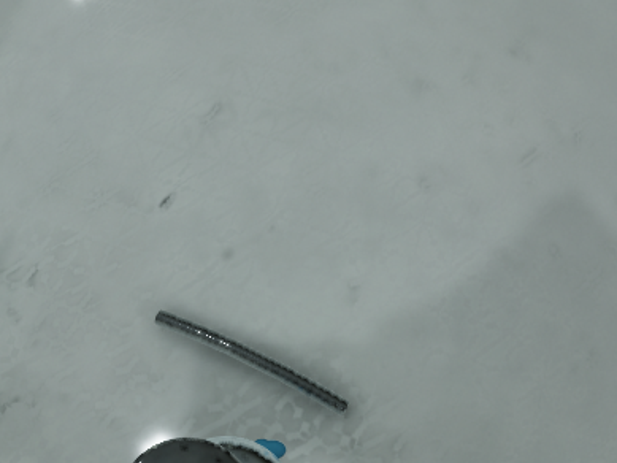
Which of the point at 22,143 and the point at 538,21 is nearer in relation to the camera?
the point at 22,143

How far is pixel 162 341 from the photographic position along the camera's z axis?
240 millimetres

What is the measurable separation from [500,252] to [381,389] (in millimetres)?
84

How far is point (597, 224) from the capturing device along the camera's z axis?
269 mm

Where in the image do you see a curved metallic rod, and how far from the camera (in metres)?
(268, 363), 0.230 metres

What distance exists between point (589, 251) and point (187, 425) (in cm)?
19.8

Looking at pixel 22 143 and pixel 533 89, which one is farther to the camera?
pixel 533 89

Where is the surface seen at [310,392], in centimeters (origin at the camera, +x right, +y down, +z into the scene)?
(0.1, 6.3, 22.6)

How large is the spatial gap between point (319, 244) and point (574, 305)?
120 mm

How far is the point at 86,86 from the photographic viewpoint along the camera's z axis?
0.974 feet

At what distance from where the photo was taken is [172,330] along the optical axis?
0.780ft

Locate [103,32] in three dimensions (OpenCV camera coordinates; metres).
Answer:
(-0.117, -0.115, 0.314)

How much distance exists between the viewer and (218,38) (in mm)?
312

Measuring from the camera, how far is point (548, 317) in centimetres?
24.8

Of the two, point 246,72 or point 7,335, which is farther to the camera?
point 246,72

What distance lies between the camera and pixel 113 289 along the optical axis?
0.249 meters

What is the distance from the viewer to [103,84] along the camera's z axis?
297mm
